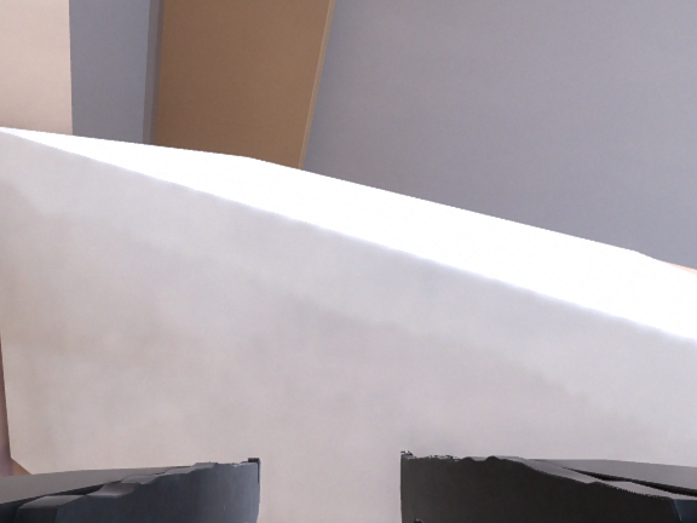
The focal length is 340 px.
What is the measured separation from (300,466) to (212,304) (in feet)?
0.225

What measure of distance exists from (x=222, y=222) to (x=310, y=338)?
50 millimetres

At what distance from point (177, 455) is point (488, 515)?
15.5 centimetres

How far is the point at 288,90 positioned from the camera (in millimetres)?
1323

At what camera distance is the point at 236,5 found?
52.74 inches

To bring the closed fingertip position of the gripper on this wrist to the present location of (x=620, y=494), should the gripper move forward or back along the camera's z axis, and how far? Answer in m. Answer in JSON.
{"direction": "back", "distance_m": 0.050}

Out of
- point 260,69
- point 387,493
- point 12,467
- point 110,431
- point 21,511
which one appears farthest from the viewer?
point 260,69

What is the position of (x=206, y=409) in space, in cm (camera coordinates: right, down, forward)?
(-5.9, 6.1, 13.6)

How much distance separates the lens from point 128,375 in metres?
0.147

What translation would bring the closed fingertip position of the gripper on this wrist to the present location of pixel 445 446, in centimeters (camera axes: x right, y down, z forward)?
(3.3, 0.5, 3.1)

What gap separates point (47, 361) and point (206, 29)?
66.51 inches

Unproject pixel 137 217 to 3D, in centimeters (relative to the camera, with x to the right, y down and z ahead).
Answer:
(-8.4, -1.7, 12.6)

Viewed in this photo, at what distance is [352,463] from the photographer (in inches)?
4.65

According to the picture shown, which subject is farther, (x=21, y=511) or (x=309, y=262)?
(x=309, y=262)

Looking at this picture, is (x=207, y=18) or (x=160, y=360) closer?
(x=160, y=360)

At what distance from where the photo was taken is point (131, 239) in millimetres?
130

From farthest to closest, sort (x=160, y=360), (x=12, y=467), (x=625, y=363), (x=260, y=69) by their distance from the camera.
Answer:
(x=260, y=69), (x=12, y=467), (x=160, y=360), (x=625, y=363)

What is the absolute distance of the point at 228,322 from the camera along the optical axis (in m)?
0.123

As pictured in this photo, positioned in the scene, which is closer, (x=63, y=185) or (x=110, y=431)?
(x=63, y=185)

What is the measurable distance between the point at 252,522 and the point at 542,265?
117mm

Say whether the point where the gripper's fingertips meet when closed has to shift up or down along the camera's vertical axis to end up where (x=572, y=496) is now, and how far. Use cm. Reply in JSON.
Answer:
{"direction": "up", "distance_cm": 3.2}

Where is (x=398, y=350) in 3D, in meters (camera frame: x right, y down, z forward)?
(0.014, 0.026, 0.105)

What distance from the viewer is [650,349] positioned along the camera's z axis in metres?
0.086

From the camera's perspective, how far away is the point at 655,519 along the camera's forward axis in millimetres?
23

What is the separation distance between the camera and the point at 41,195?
0.142 m

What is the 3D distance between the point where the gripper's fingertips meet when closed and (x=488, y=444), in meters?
0.051

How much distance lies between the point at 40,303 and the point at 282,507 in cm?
15.3
